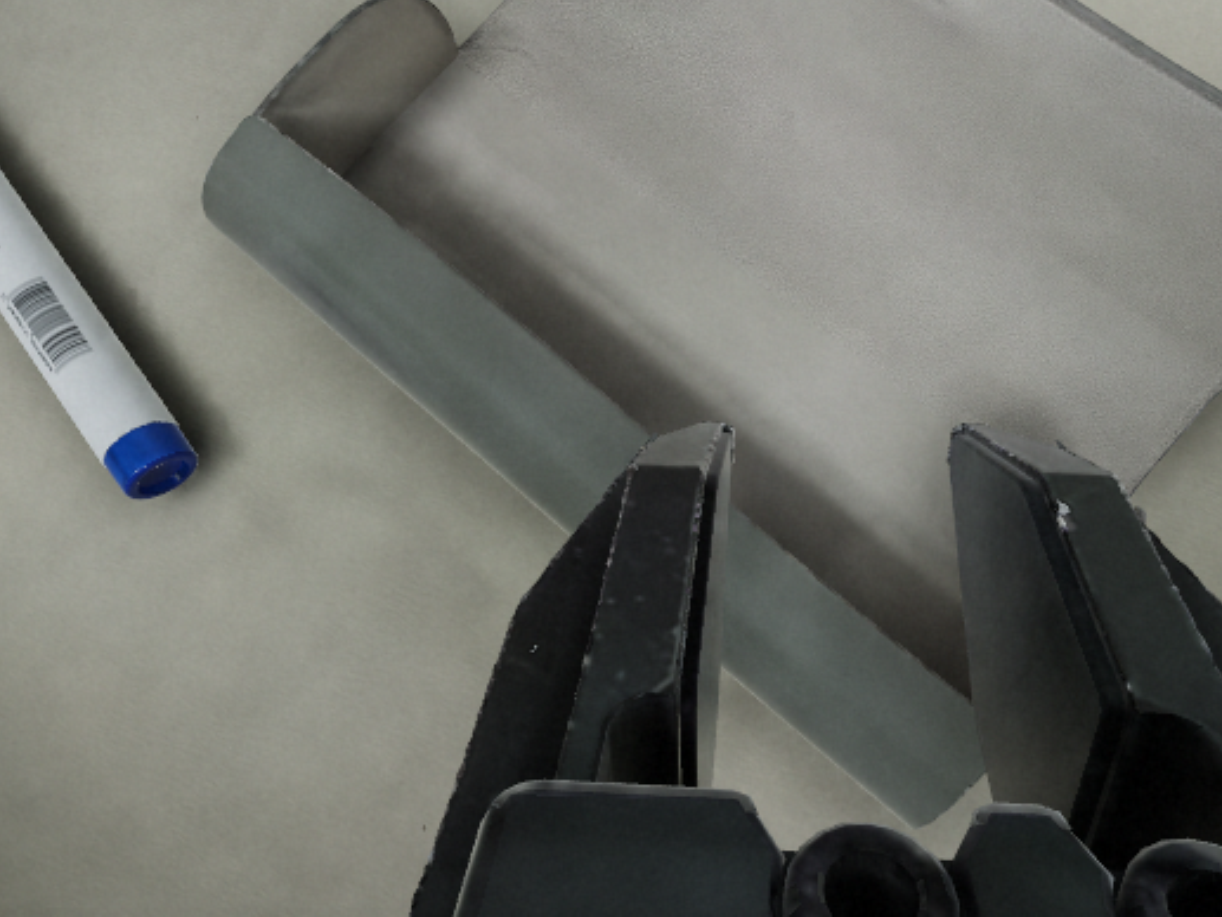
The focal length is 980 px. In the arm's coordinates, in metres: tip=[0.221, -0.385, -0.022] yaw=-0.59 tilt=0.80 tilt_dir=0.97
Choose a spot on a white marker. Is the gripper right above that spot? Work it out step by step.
White marker: pixel (98, 369)
Spot straight below the gripper: (799, 530)
Error right in the picture ~ -0.122 m
Error up in the picture ~ 0.023 m
Picture right, in the arm's axes = (cos(yaw), sin(yaw)) = (cos(-0.59), sin(-0.59)) = (0.831, -0.556)
Picture up, in the arm's axes = (-sin(yaw), cos(yaw)) = (0.556, 0.831)
Move = error right * picture right + error up * picture up = -0.122 * (0.831, -0.556) + 0.023 * (0.556, 0.831) = (-0.089, 0.087) m
Goal = tip + move = (0.221, -0.385) + (-0.089, 0.087) = (0.132, -0.298) m
Distance to move = sqrt((-0.089)**2 + 0.087**2) = 0.124 m
Lined up (within 0.02 m)? 0.124 >= 0.02, so no
